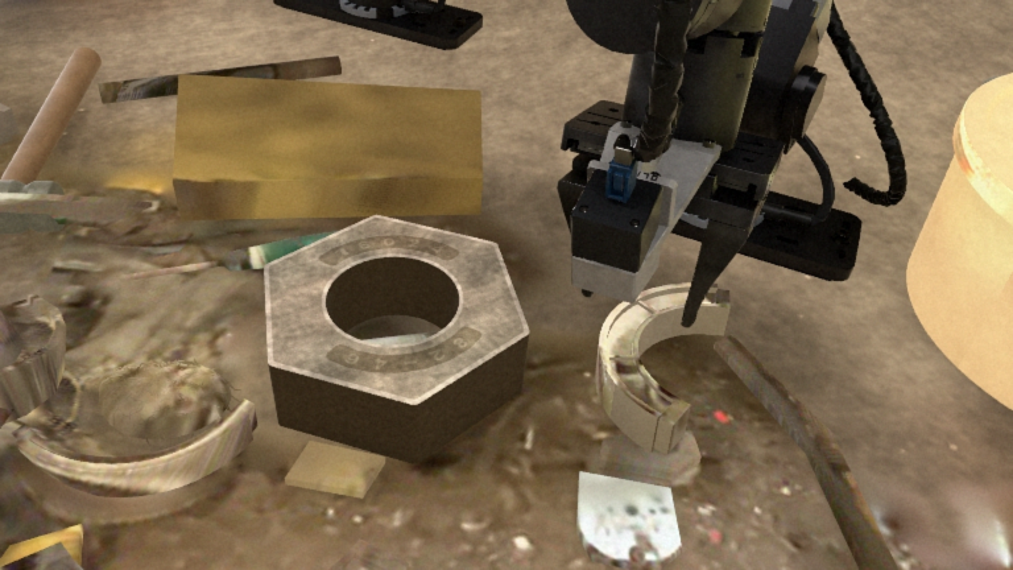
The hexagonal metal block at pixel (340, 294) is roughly 5 inches across.
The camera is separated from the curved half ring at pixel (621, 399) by 17 inches.
